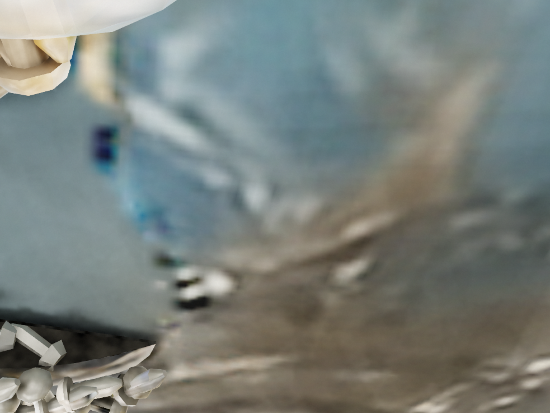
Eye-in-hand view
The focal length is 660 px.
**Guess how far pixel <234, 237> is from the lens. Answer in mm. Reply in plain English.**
Around 67mm.

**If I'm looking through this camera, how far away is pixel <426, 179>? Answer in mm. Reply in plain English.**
About 62mm from the camera.

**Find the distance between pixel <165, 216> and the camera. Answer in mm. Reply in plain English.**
Depth: 65mm.

